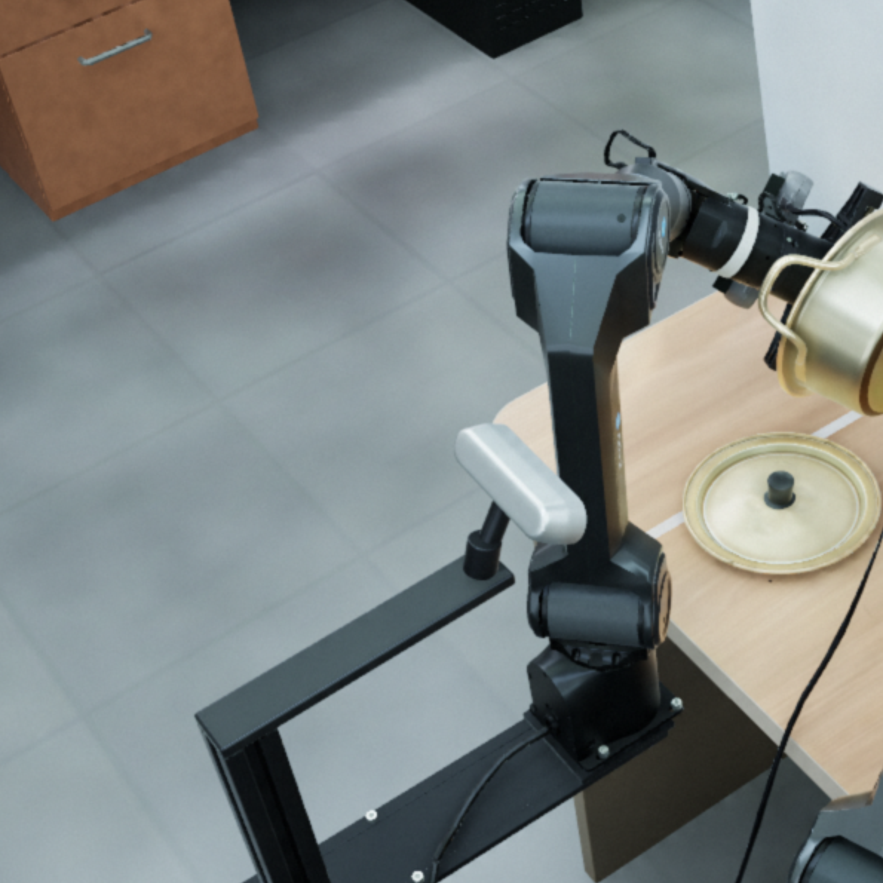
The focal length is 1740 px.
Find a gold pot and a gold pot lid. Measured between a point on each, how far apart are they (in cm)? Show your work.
Gold pot: at (862, 322), depth ≈ 127.3 cm
Gold pot lid: at (747, 493), depth ≈ 149.7 cm
Gap in the image plane ≈ 13.9 cm
Depth gap = 149.7 − 127.3 = 22.4 cm
Distance = √(gap in the image plane² + depth gap²) = √(13.9² + 22.4²) = 26.4 cm
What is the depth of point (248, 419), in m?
2.771
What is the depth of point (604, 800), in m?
2.010
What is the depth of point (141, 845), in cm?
221.2
